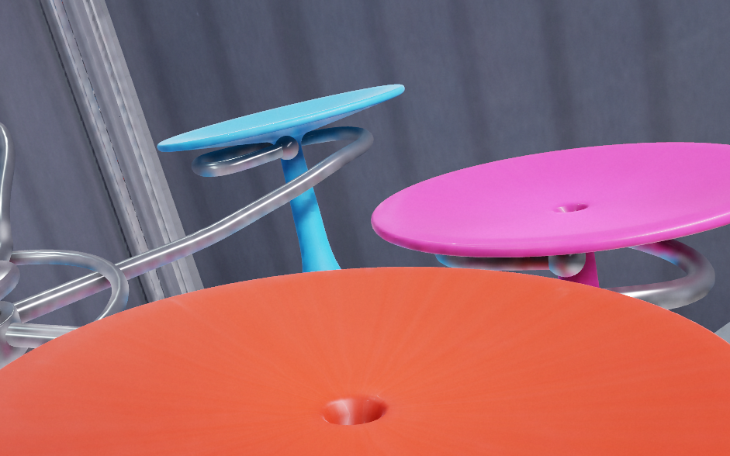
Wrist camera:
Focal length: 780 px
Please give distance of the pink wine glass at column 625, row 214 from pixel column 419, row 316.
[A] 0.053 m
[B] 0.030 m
A

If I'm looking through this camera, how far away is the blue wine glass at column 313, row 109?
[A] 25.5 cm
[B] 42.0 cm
A

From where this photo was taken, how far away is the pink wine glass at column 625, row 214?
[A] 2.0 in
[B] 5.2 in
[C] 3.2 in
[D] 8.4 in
B

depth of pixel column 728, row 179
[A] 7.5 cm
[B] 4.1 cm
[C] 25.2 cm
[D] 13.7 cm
D

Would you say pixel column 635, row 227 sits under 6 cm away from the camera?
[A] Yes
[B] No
B

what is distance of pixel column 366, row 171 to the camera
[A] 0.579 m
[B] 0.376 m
A

